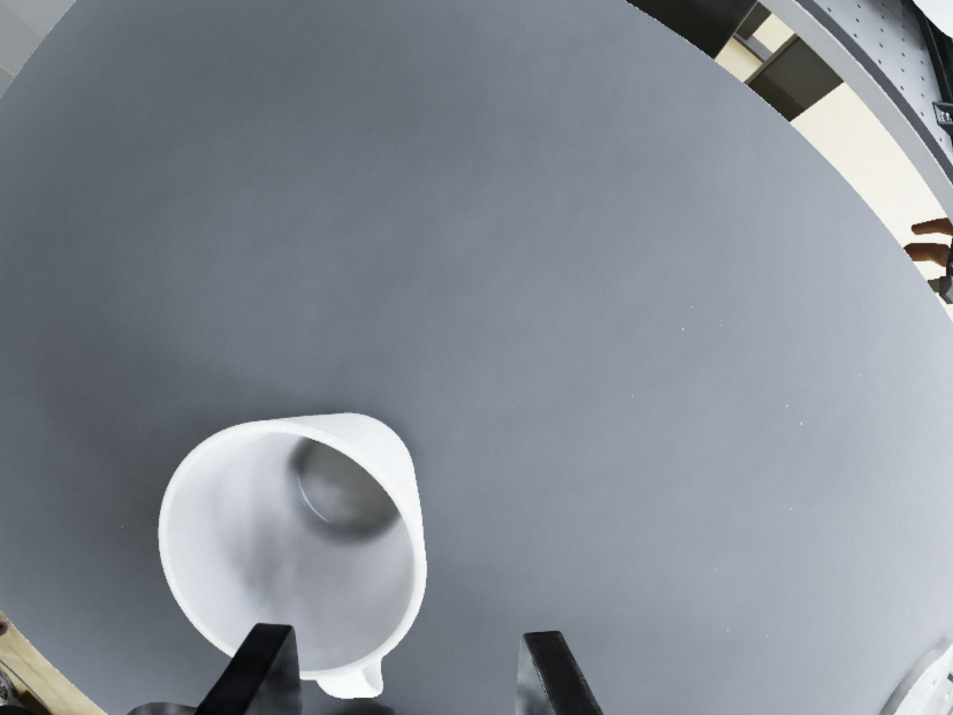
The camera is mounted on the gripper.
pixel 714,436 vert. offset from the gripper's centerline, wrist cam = 0.6 in up
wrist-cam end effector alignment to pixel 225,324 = 4.3 in left, 3.3 in up
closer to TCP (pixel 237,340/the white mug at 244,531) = the white mug
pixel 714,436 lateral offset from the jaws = 7.1 in right
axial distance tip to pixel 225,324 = 6.8 in
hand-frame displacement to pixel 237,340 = 4.0 in left, 2.9 in up, 6.8 in forward
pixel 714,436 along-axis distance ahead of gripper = 6.7 in
